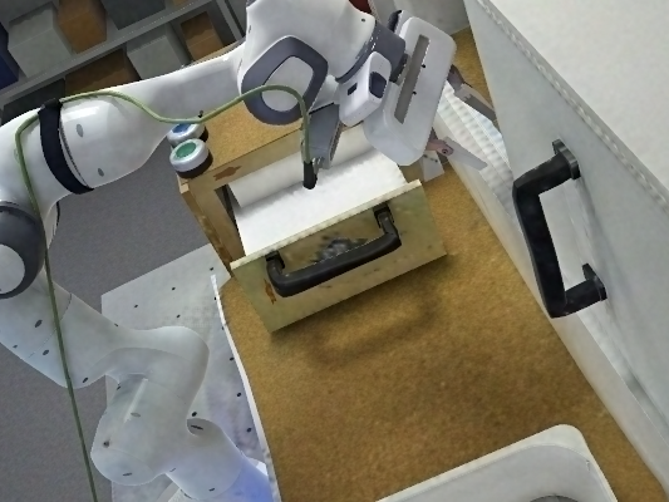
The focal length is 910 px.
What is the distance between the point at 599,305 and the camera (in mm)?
1001

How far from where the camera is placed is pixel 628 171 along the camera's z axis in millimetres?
694

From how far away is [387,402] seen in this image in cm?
138.5

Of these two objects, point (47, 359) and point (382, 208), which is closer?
point (47, 359)

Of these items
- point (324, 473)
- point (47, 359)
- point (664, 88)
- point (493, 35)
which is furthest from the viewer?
point (324, 473)

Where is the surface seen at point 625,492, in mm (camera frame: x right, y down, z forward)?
(366, 303, 1147)

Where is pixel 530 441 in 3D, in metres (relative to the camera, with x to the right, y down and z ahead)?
(0.242, 0.235, 1.130)

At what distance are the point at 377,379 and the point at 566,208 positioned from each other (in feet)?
1.837

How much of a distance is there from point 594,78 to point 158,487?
1.231 meters

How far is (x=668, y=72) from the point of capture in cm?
71.8

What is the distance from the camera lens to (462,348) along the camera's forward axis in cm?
140.5

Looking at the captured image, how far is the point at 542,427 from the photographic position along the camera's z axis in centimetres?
125.6

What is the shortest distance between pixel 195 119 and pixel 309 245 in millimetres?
474

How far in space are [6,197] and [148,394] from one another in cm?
34.3

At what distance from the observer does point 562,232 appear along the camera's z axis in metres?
1.020

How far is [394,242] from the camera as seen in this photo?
4.608 feet

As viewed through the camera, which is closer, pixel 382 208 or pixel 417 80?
pixel 417 80

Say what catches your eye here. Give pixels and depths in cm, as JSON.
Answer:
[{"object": "button", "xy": [181, 166], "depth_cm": 158.3}]
